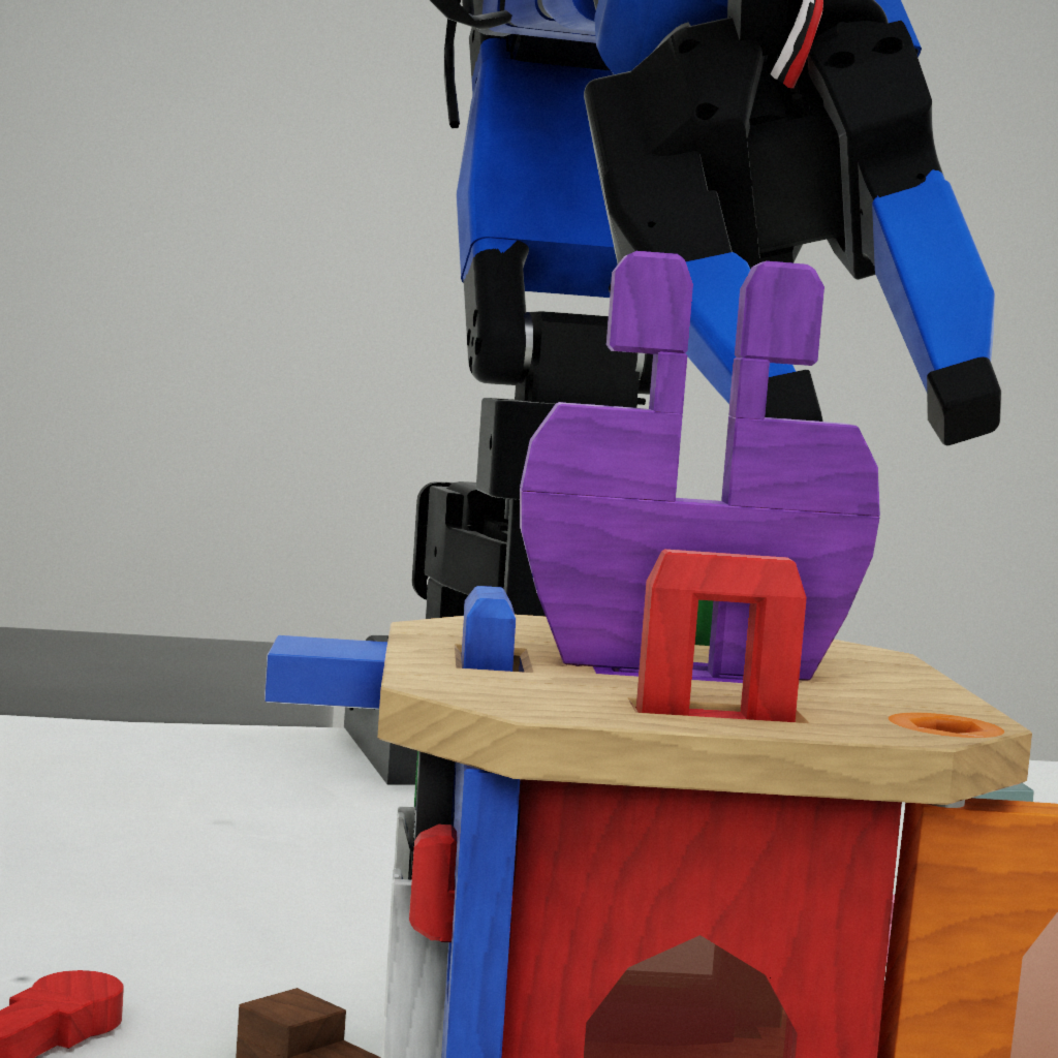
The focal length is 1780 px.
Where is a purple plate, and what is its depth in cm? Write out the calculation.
Location: (827, 520)
Endpoints: (525, 456), (878, 473)
Size in pixels = sqrt((878 - 525)^2 + (473 - 456)^2) = 353 px
Actual size ≈ 5.1 cm
Distance from the camera = focal length * actual size / size in pixels = 1780 * 5.1 / 353 = 25.7 cm
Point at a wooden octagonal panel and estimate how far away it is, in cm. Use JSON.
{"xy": [938, 730], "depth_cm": 23.0}
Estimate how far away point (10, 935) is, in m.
0.38
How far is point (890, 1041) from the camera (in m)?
0.24
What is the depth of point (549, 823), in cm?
22.9
